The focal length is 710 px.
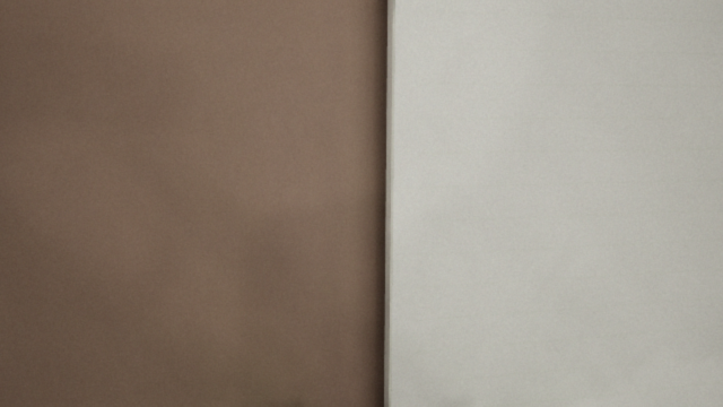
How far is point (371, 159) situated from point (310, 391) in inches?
2.04

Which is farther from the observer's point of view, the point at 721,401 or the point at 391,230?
the point at 721,401

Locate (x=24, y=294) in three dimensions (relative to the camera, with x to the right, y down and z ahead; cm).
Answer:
(-6.5, 1.8, 13.8)

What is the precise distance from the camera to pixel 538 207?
153 mm

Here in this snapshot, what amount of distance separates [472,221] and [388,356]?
1.34 inches

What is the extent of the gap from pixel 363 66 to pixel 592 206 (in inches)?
2.31

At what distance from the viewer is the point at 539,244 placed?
0.507 ft

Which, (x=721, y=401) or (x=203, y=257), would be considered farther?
(x=721, y=401)

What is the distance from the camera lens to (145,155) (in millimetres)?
140

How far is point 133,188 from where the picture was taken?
140 millimetres

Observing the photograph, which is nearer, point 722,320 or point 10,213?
point 10,213

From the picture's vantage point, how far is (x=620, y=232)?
0.159 meters

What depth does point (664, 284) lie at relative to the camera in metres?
0.164

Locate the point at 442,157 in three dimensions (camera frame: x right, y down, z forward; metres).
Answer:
(0.017, -0.009, 0.146)

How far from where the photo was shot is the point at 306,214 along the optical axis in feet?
0.489

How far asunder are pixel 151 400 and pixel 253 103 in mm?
64

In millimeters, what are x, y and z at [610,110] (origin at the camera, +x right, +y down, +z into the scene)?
(54, -20, 154)

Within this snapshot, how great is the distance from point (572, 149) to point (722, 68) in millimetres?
40

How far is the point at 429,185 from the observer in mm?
146

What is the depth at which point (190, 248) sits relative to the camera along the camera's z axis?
144mm

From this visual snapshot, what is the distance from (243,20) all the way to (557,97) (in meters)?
0.067
